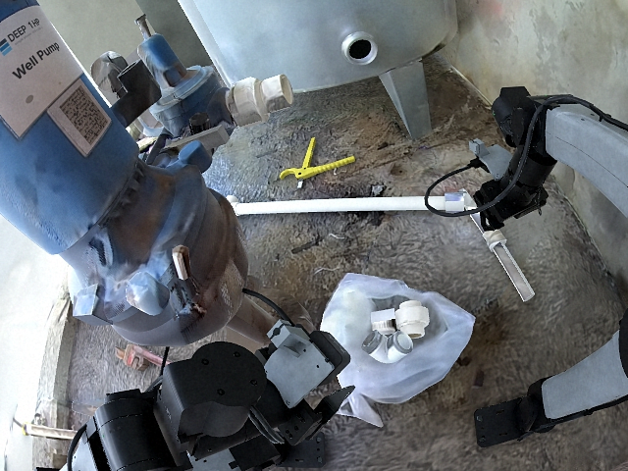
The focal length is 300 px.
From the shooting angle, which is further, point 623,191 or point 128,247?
point 128,247

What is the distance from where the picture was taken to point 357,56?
2.042 ft

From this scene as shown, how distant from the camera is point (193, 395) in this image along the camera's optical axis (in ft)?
0.544

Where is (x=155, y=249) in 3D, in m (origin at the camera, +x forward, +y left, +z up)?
(0.233, 0.134, -0.012)

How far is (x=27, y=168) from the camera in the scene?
0.453 feet

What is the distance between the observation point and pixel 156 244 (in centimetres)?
23.5

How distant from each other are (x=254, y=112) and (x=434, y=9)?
0.593 metres

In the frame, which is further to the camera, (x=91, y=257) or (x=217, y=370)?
(x=91, y=257)

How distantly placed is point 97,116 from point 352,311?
1.541 ft

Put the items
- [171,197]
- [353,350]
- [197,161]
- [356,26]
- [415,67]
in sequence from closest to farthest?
1. [171,197]
2. [197,161]
3. [353,350]
4. [356,26]
5. [415,67]

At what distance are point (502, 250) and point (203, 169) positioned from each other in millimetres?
534

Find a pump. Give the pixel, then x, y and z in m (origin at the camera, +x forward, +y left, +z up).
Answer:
[60,185], at (0.162, 0.181, 0.035)

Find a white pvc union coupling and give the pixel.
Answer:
[412,316]

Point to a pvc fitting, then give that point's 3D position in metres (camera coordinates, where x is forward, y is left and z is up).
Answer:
[376, 340], at (0.462, -0.100, -0.168)

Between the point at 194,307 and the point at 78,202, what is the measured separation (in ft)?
0.470

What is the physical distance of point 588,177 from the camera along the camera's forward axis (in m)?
0.183

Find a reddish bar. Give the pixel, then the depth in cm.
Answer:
[135,355], 64.4 cm

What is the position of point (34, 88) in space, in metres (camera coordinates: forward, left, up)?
(0.123, 0.184, 0.097)

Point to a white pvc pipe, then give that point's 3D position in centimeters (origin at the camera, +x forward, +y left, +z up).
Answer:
(334,203), at (69.1, -4.6, 7.3)

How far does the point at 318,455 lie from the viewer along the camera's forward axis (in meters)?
0.429

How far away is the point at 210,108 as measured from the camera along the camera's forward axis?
0.317 metres

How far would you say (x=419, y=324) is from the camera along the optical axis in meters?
0.476

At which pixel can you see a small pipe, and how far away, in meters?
[510,269], 0.487 meters
